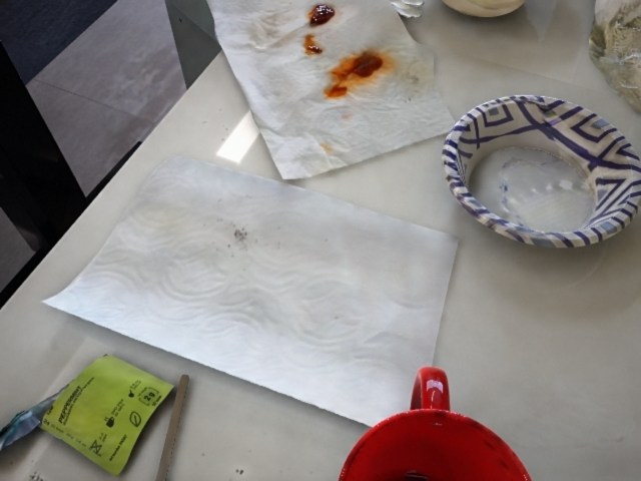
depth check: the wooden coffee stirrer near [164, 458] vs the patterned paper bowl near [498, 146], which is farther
Comparing the patterned paper bowl near [498, 146] and the wooden coffee stirrer near [164, 458], the more distant object is the patterned paper bowl.
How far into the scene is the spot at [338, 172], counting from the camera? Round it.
Relative to the camera, the spot at [338, 172] sits at a depth of 0.50 m.
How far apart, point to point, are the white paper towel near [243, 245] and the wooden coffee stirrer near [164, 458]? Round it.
A straight line from the white paper towel near [243, 245] to the wooden coffee stirrer near [164, 458] would be 0.17 m long.
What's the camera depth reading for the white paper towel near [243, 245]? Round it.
The camera sees the white paper towel near [243, 245] at a depth of 0.46 m.
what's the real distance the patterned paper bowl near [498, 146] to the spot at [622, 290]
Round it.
A straight line from the patterned paper bowl near [498, 146] to the spot at [622, 290] would be 0.16 m long.
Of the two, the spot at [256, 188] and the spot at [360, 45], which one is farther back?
When the spot at [256, 188] and the spot at [360, 45] are compared by camera distance, the farther is the spot at [360, 45].
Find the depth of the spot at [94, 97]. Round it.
The picture puts the spot at [94, 97] at a depth of 1.82 m.
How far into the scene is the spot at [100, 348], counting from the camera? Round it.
From where the picture was taken, the spot at [100, 348] is about 0.42 m away.
